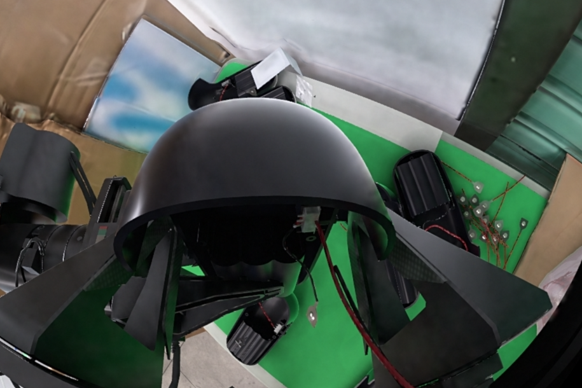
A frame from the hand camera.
the white paper label at (281, 61) depth along approach from the jaw tips (inches) = 10.6
jaw tips to the black battery holder at (260, 319) forward along the gripper's axis (inches) = 2.1
the white paper label at (281, 61) left-right relation to gripper = right
fingertip distance (point (397, 291)) (inches) = 7.7
point (334, 326) depth along approach from the jaw tips (inches) = 1.0
